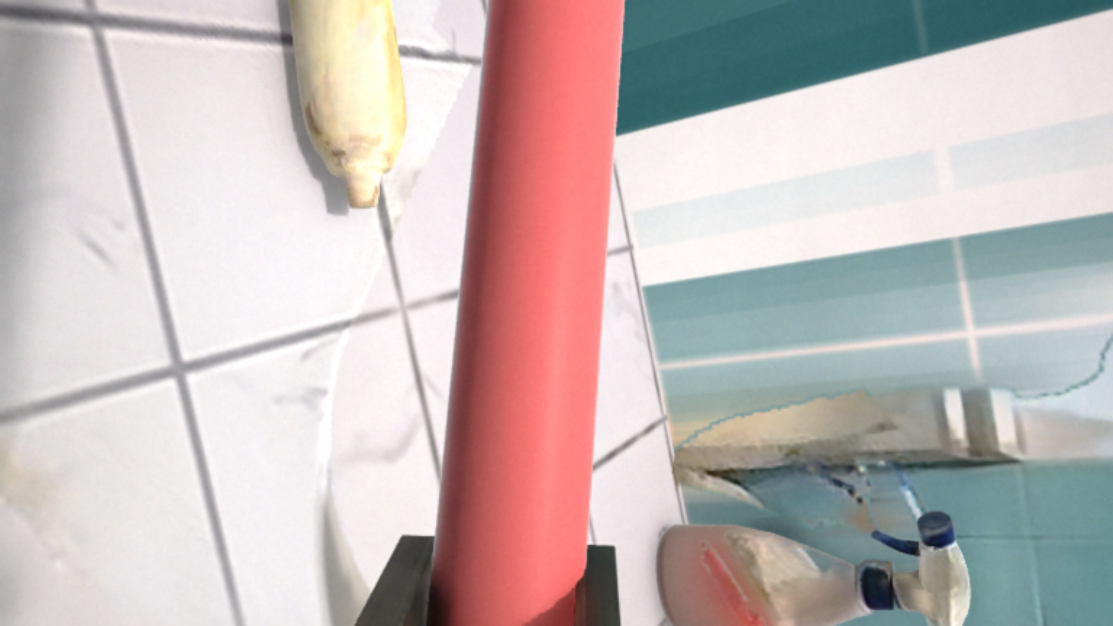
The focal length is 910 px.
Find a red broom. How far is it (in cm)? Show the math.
Position in the image: (544, 261)
Endpoints: (458, 306), (602, 320)
Size in pixels = √((602 - 458)² + (320 - 306)²) = 145 px
Real size ≈ 2.4 cm
Depth = focal length × real size / size in pixels = 910 × 2.4 / 145 = 15.1 cm
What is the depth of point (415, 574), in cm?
14.1
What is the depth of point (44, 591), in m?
0.330
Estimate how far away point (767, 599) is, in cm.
69.0
